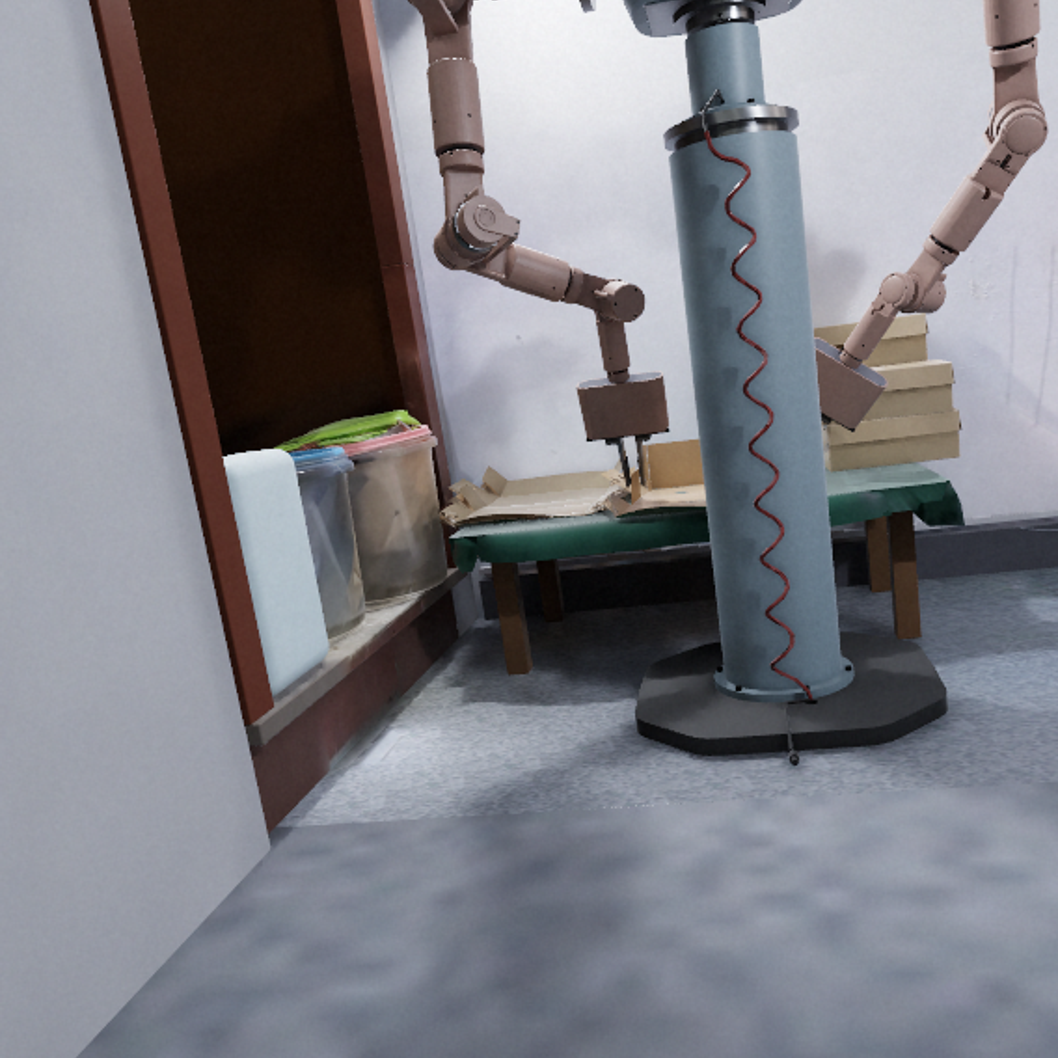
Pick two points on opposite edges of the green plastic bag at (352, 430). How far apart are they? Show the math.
Real size ≈ 24.7 cm
Edge pixels: (285, 442), (414, 420)
Size in pixels = √((414 − 285)² + (442 − 420)²) = 131 px
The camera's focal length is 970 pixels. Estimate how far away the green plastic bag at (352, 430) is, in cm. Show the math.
Depth = focal length × real size ÷ size in pixels = 970 × 24.7 ÷ 131 = 182.9 cm
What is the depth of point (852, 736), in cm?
126.9
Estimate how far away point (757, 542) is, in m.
1.370
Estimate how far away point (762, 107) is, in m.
1.252
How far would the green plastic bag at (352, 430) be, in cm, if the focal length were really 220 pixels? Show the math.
Depth = focal length × real size ÷ size in pixels = 220 × 24.7 ÷ 131 = 41.5 cm
